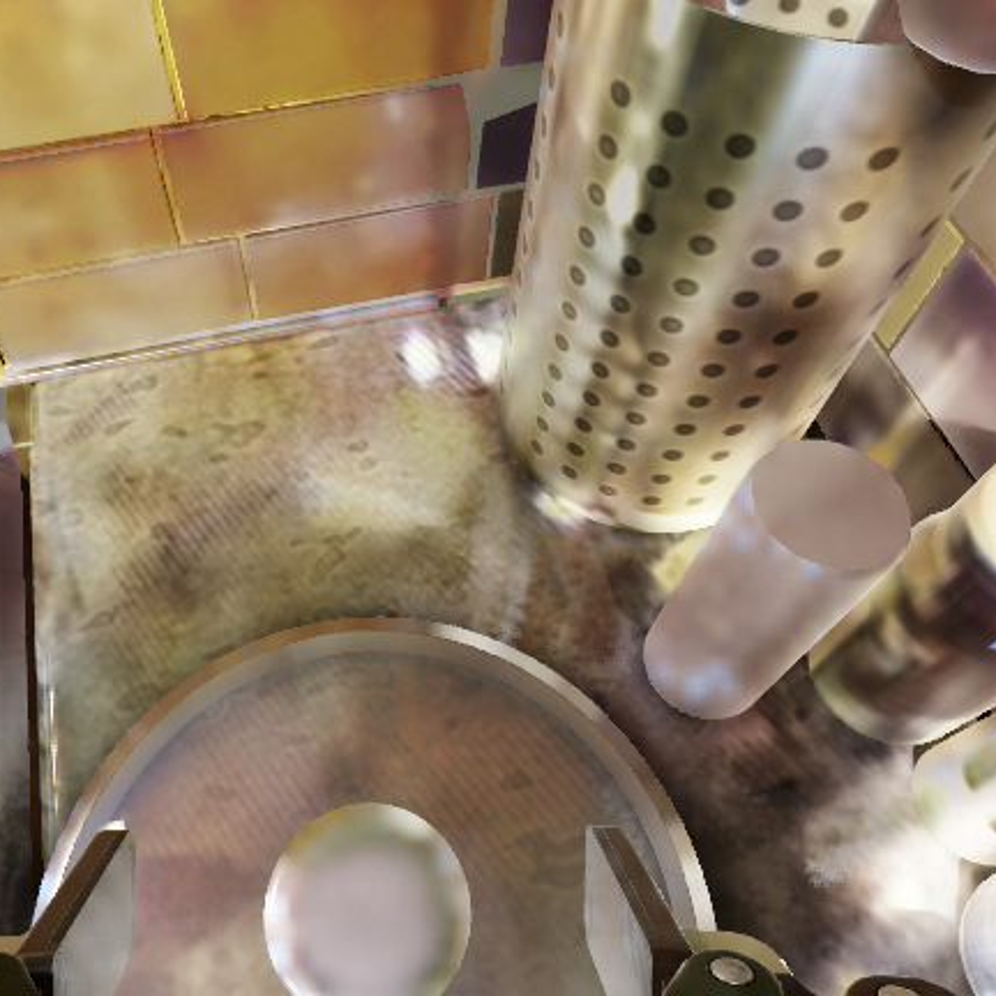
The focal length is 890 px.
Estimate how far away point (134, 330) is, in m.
0.35
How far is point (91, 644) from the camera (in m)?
0.29
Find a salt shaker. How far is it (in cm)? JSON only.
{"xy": [706, 646], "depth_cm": 24.3}
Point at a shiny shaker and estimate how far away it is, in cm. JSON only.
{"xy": [983, 801], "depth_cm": 23.5}
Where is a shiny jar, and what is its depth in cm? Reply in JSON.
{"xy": [891, 678], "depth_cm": 24.8}
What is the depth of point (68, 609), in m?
0.30
